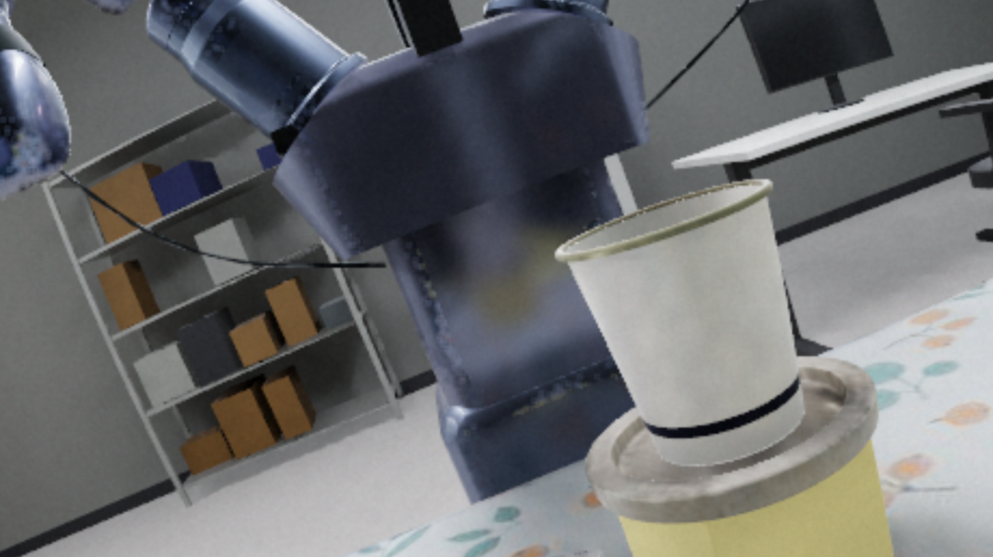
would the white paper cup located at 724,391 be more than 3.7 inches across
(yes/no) no
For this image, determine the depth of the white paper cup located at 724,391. 9.1 inches
